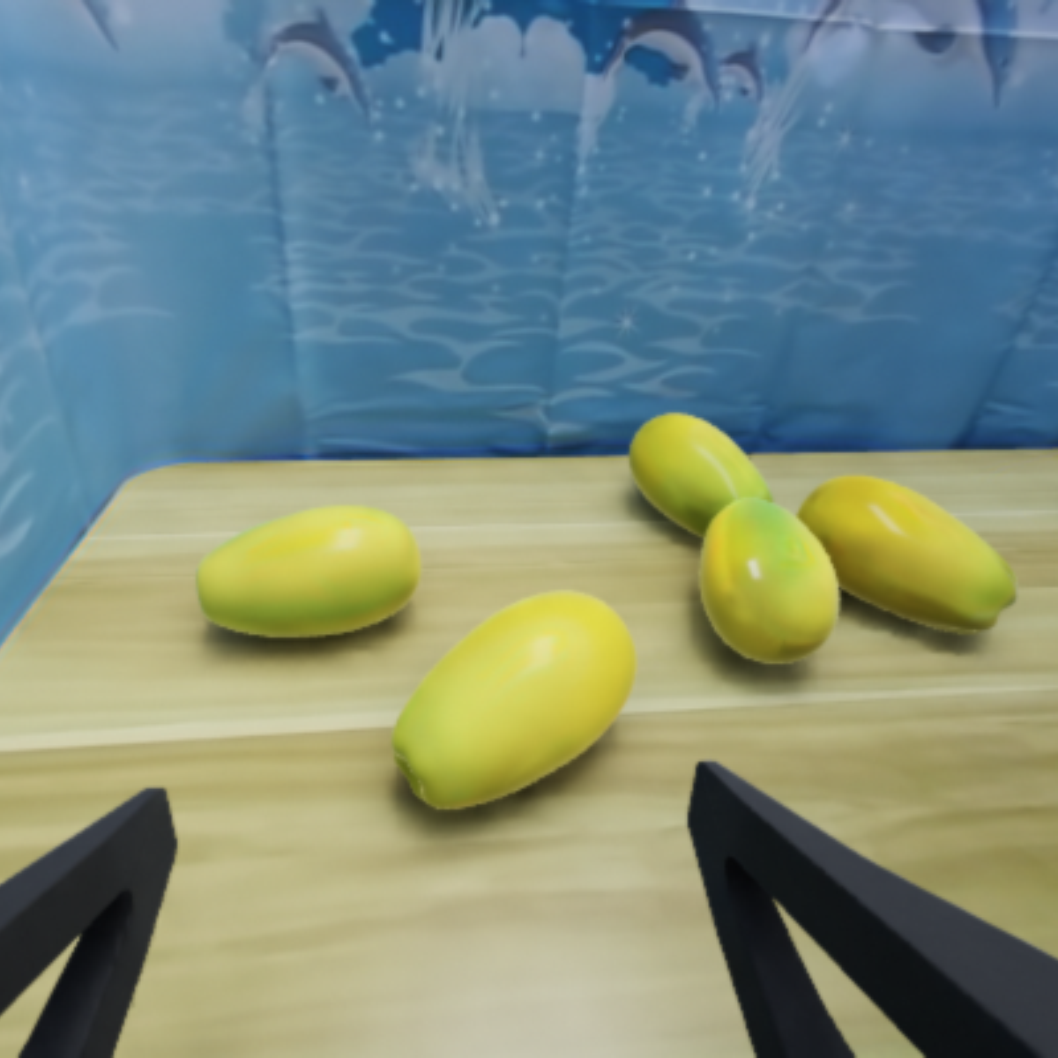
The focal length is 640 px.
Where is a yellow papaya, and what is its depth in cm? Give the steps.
Location: (532, 715)
Edges: (408, 780), (621, 620)
Apparent span = sqrt((621 - 408)^2 + (780 - 620)^2) = 266 px
Real span ≈ 10.6 cm
Distance = focal length * real span / apparent span = 640 * 10.6 / 266 = 25.5 cm
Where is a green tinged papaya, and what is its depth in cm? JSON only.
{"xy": [778, 622], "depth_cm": 29.9}
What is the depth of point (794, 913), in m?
0.08
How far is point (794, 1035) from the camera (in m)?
0.08
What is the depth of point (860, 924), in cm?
6.8
